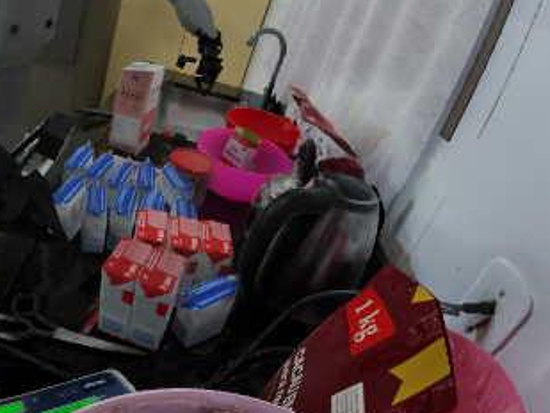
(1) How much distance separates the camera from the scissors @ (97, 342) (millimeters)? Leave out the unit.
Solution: 425
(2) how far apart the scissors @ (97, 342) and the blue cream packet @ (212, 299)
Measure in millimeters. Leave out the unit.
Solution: 154
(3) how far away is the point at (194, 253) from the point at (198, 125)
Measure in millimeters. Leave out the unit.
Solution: 1089
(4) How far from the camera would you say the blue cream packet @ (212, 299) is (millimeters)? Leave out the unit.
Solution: 461
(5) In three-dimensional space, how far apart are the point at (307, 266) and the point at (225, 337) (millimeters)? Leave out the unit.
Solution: 153
